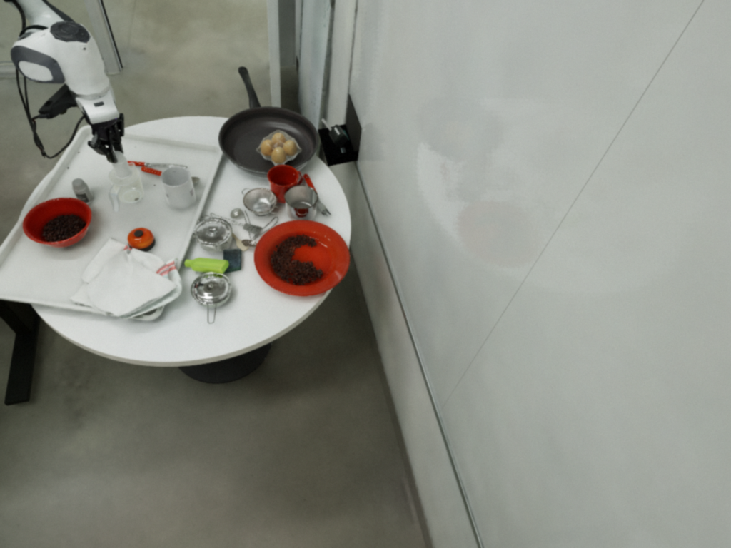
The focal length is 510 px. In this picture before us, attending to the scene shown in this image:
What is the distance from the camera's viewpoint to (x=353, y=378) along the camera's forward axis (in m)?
1.999

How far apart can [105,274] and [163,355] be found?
0.866ft

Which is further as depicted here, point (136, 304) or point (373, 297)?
point (373, 297)

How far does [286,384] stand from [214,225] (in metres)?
0.803

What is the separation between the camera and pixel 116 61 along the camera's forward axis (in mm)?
2881

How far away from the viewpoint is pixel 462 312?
3.667ft

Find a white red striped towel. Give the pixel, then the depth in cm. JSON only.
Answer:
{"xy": [130, 290], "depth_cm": 121.6}

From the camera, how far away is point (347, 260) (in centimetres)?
139.5

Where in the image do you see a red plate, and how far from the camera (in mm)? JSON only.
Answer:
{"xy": [331, 247], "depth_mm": 1432}

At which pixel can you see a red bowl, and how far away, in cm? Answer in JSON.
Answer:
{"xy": [33, 232], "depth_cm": 131.4}

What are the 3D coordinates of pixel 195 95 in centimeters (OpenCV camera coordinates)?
(-97.4, -101.9, 289.9)

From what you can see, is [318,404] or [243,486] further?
[318,404]

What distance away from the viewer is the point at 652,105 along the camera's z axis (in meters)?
0.550

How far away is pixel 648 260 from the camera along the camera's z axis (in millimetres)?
583

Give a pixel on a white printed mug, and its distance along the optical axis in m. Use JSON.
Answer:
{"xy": [175, 175], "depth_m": 1.448}

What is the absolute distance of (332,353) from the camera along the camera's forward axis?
2052mm

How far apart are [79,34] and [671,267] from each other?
1.169 m

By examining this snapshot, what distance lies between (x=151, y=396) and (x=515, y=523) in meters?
1.392

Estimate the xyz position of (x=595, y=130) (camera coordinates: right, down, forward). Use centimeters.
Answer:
(29.0, -18.1, 64.1)

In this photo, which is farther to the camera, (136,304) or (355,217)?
(355,217)

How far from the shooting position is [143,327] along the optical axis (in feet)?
4.055

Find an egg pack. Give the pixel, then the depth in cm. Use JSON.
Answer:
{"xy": [285, 148], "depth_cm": 155.7}
